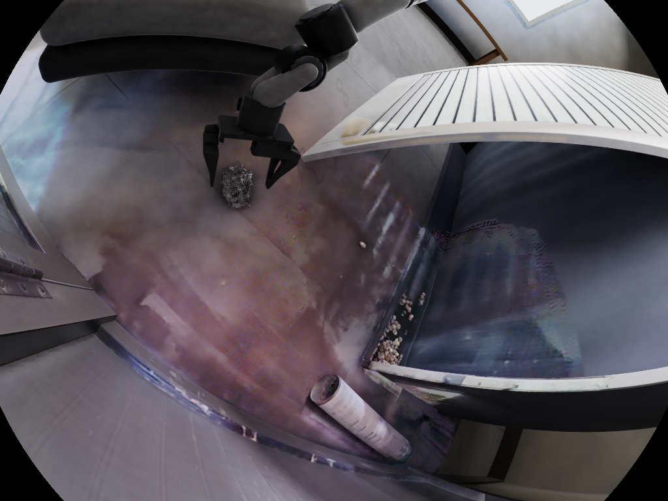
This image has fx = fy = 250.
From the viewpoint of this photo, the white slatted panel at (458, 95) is 41.6 centimeters away.
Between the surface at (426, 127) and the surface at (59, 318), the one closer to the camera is the surface at (59, 318).
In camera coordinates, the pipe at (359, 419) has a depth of 36.2 centimeters.
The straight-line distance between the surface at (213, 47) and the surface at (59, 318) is 41.3 centimeters.
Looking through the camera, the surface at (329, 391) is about 40.7 centimeters away.
